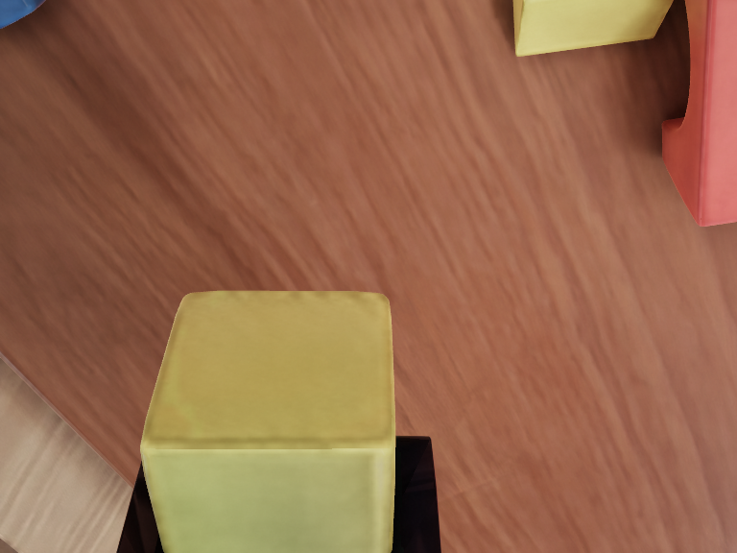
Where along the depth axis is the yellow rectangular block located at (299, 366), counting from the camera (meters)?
0.102
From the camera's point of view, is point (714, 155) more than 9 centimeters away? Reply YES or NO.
YES
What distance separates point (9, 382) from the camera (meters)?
0.260
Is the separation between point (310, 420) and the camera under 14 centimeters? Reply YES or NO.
YES
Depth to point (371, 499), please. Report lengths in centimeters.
9.7
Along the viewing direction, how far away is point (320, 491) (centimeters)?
9.6
